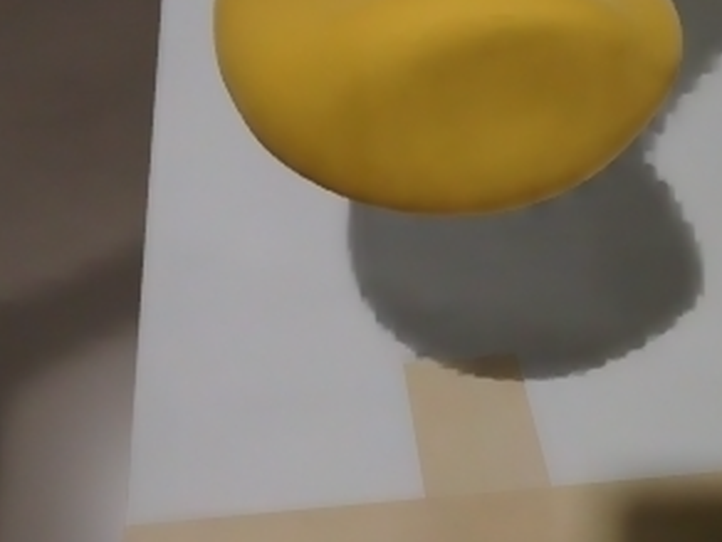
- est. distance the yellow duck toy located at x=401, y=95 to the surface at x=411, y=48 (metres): 0.007
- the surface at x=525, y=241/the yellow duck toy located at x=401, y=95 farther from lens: surface at x=525, y=241
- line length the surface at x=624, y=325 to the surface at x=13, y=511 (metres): 1.061
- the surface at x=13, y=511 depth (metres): 1.283
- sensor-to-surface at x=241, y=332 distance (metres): 0.306
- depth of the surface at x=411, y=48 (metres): 0.189
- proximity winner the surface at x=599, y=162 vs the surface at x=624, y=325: surface at x=599, y=162
